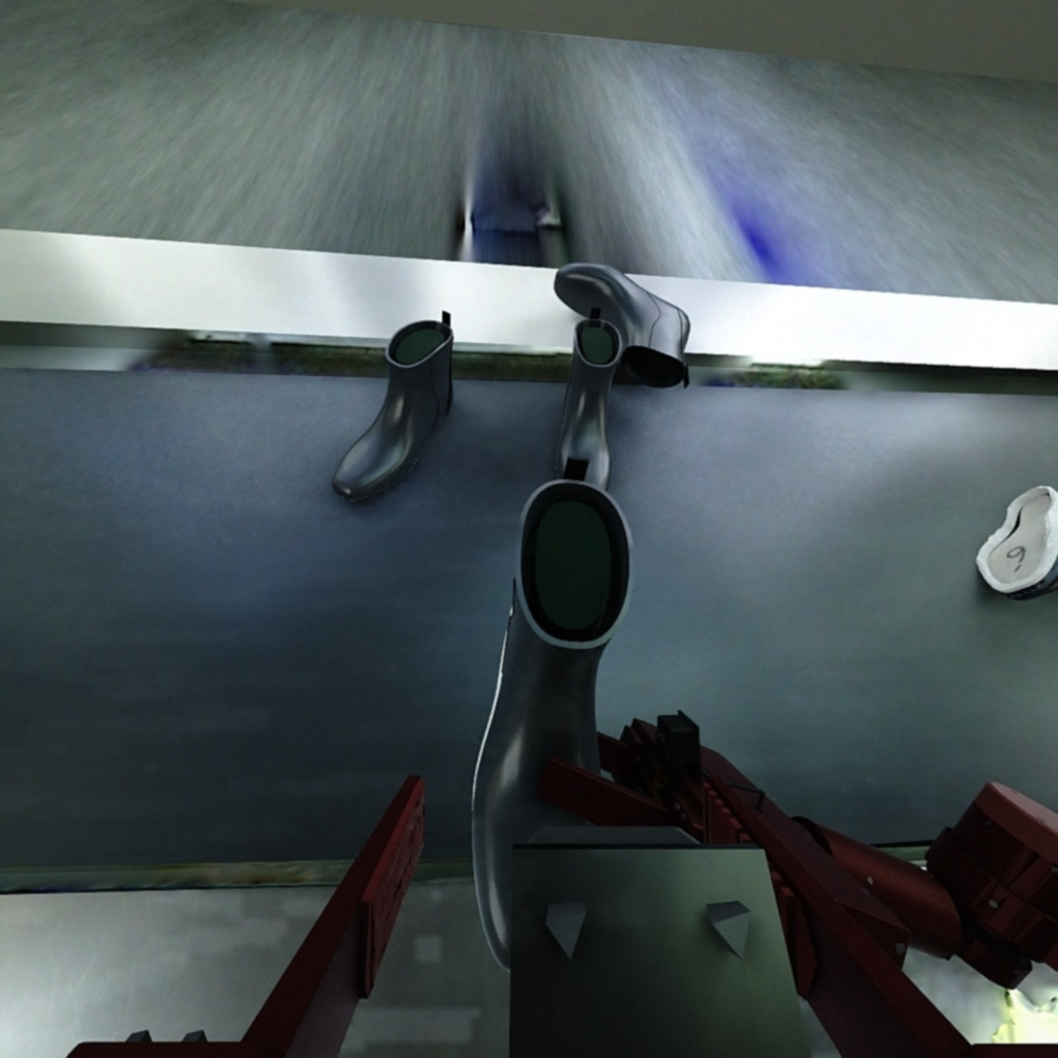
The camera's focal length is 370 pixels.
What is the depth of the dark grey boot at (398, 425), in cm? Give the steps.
Real size ≈ 28.2 cm
Opposite edges: (368, 498), (446, 312)
Size in pixels = √((446 − 368)² + (498 − 312)²) = 202 px
Distance = focal length × real size ÷ size in pixels = 370 × 28.2 ÷ 202 = 51.7 cm
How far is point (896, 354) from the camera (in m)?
0.682
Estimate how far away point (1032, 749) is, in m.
0.438
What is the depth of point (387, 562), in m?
0.486
